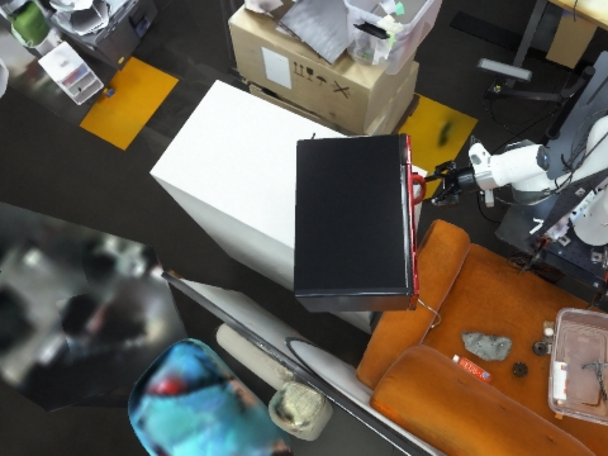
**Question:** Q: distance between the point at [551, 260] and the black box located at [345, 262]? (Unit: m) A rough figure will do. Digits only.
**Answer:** 1.0

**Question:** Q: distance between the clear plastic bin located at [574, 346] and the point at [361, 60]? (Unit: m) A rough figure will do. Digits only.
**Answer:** 1.5

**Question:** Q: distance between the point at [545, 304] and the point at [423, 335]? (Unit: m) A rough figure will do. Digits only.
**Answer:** 0.5

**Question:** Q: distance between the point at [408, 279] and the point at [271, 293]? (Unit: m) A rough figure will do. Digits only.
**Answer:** 1.5

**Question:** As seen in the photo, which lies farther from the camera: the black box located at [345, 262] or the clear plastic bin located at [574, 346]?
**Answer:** clear plastic bin

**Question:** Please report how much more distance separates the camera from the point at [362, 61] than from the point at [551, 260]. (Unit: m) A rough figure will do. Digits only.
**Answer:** 0.3

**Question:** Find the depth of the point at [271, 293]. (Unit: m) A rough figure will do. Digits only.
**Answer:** 2.8

